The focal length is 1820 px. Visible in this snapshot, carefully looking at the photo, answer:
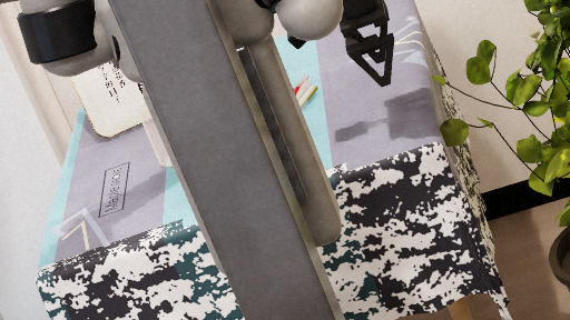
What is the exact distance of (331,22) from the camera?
84.37 inches

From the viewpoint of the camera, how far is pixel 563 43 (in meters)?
2.76

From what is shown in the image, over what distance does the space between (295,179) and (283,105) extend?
9.4 cm

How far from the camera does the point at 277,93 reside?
2207 millimetres

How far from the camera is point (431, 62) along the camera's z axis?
291.0cm

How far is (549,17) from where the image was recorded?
9.206 ft

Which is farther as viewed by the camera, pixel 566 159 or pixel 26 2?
pixel 566 159

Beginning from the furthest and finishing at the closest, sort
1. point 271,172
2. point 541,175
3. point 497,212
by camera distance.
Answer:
1. point 497,212
2. point 541,175
3. point 271,172

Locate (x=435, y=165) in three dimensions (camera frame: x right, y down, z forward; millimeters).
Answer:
(209, 7, 2524)

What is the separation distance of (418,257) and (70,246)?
503 millimetres

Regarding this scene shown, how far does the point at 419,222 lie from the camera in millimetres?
2557

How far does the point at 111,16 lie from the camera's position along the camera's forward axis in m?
2.17

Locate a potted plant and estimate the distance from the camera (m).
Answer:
(550,43), 2.787 m

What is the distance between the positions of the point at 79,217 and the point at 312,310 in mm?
648

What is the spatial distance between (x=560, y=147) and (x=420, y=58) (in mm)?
263

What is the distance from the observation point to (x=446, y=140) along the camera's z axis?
2.56 m

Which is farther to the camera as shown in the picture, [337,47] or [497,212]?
[497,212]

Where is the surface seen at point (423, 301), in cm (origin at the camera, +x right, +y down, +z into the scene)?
(19.8, 20.3, 260.1)
